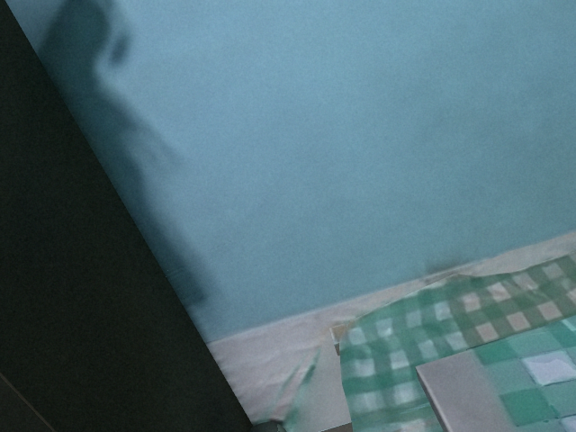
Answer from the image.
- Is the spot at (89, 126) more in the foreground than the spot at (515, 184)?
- Yes
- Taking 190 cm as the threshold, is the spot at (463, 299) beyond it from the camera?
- No
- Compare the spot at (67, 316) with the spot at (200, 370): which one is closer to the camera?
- That would be the spot at (67, 316).
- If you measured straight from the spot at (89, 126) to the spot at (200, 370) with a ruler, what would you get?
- I get 50.5 cm.
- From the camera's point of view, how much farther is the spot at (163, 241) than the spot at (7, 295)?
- 40.1 cm more distance.
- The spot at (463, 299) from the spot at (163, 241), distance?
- About 61.4 cm apart.
